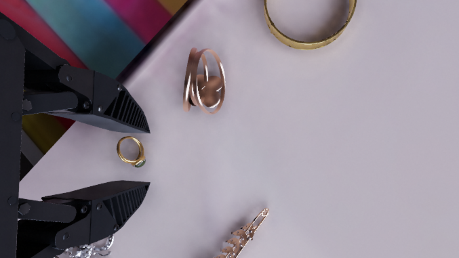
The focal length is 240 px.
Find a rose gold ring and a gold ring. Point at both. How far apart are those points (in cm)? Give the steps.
Rose gold ring: pixel (211, 98), depth: about 17.0 cm
Gold ring: pixel (138, 162), depth: about 17.8 cm
Offset in the image plane: about 7.3 cm
Depth offset = 17.8 - 17.0 = 0.8 cm
Straight-line distance = sqrt(offset in the image plane^2 + depth offset^2) = sqrt(7.3^2 + 0.8^2) = 7.3 cm
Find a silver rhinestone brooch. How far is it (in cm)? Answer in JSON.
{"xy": [82, 255], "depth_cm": 18.5}
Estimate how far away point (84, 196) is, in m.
0.125
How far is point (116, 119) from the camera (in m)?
0.137
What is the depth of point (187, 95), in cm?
14.5
